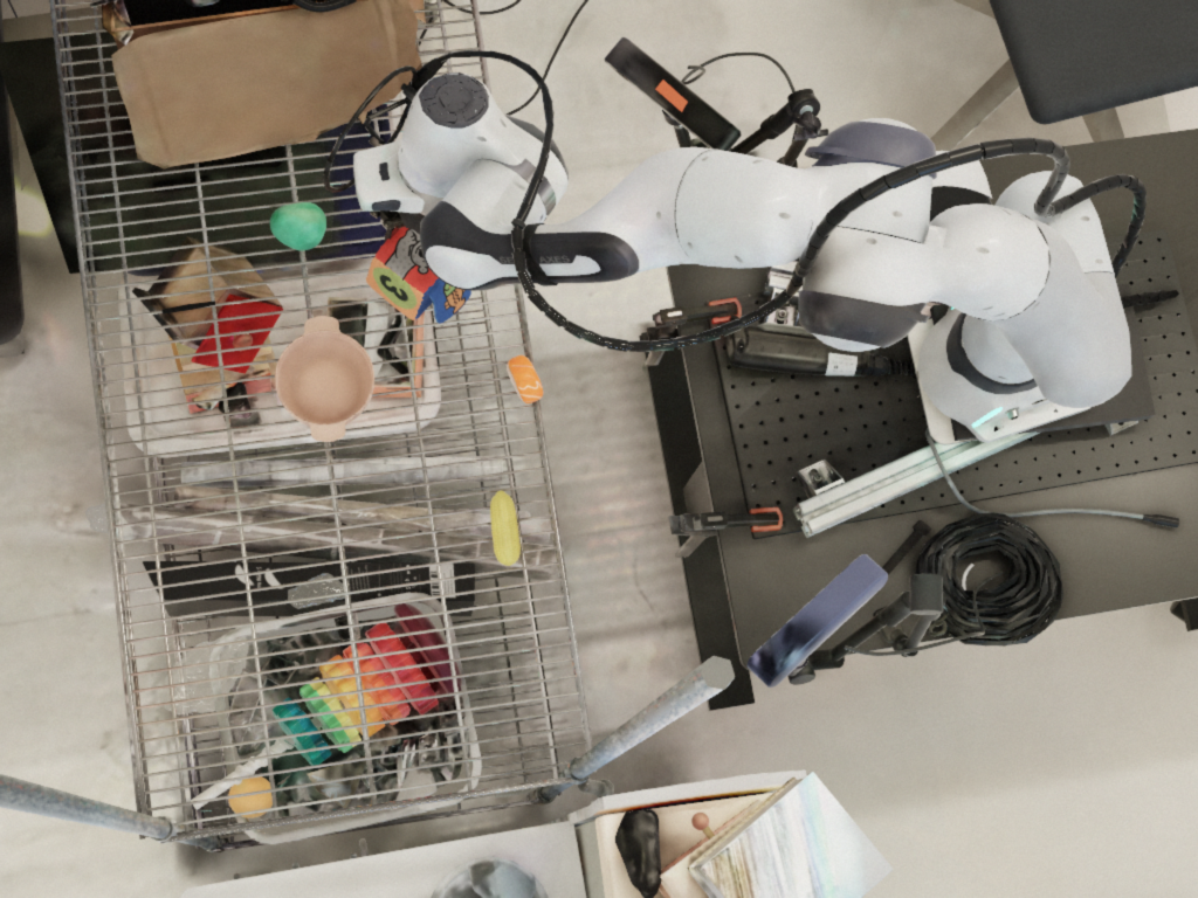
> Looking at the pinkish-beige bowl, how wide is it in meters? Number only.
0.12
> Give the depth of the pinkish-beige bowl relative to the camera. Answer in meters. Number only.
2.42
